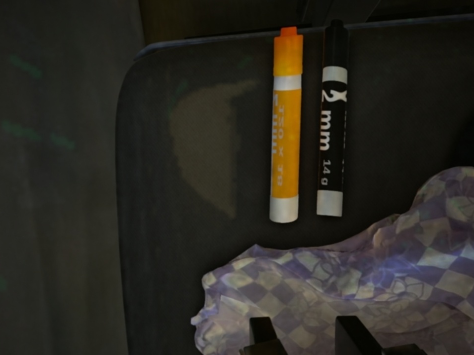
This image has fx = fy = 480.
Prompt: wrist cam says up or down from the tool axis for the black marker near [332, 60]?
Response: It has to go up to point at the black marker near [332, 60].

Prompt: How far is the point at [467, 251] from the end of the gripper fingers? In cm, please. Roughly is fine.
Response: About 13 centimeters straight-line.

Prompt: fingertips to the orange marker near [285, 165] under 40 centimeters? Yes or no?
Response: Yes

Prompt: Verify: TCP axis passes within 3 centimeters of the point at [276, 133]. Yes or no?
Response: No

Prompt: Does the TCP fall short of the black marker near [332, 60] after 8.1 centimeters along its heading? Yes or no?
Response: Yes

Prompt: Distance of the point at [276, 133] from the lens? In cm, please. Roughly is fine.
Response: Its depth is about 31 centimeters.

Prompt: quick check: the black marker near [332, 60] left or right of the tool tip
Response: My answer: right.

